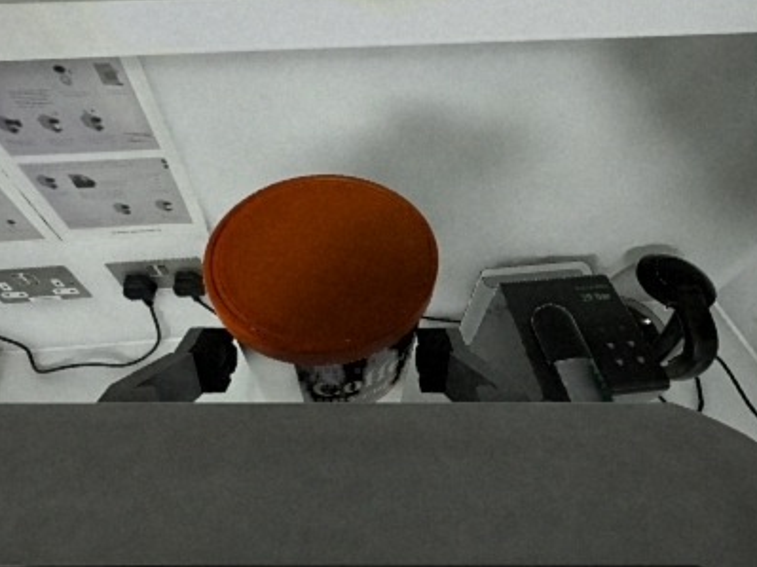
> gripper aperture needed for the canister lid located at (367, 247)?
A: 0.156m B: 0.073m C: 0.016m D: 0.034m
B
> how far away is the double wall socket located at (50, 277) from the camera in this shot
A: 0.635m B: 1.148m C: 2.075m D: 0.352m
A
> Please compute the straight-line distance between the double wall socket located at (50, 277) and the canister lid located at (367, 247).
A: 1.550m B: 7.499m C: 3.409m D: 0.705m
D
